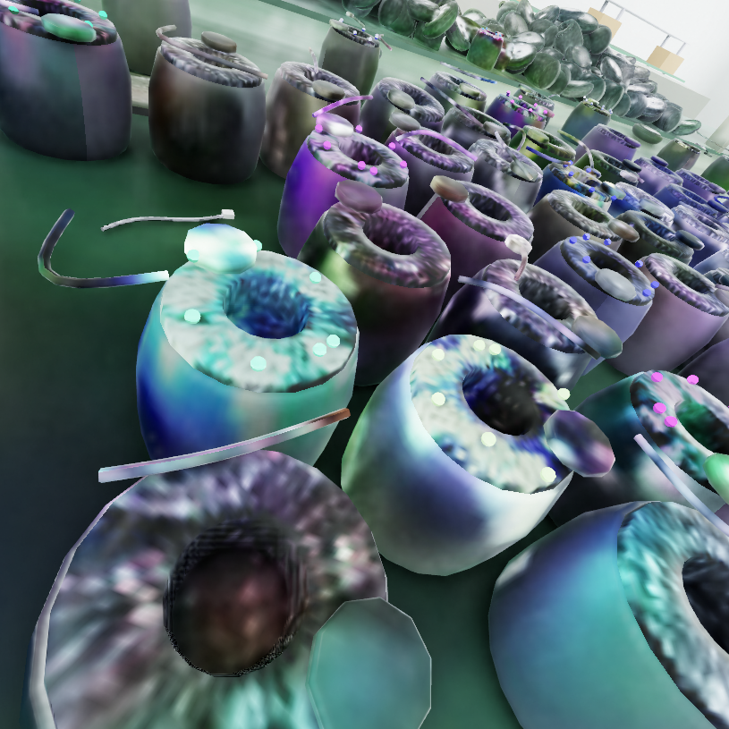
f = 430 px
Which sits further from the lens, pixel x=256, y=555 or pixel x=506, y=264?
pixel x=506, y=264
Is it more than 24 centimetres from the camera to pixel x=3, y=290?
nope
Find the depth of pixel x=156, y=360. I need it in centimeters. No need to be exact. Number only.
9
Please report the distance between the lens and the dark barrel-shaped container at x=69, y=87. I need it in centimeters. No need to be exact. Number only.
16
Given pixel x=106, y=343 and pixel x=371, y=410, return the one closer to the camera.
pixel x=371, y=410
